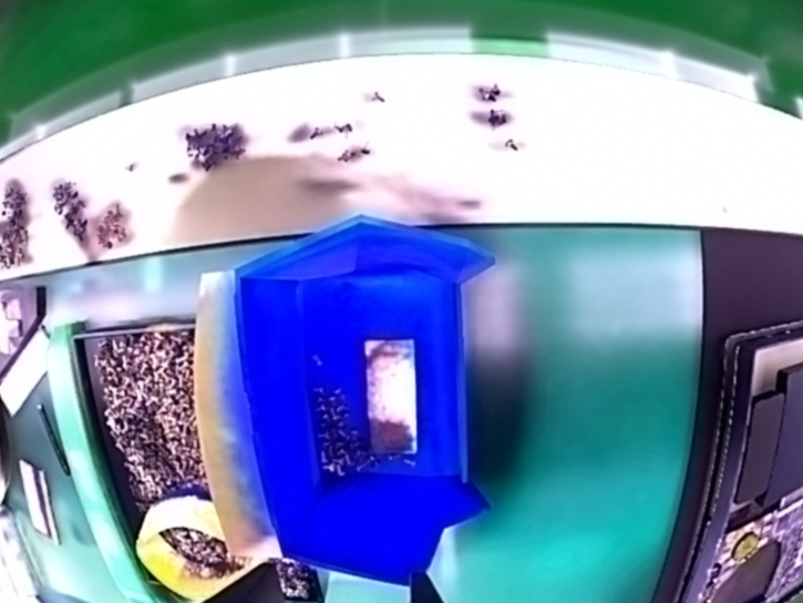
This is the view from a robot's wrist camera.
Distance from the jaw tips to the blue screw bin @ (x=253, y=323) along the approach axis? 51 millimetres.
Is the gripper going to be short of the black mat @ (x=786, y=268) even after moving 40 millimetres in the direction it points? Yes.
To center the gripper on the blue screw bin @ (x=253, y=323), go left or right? Left.
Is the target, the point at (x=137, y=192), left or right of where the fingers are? Left.
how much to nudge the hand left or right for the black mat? Right 233 millimetres.
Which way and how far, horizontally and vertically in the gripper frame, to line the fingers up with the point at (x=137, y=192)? Left 105 millimetres, up 97 millimetres.
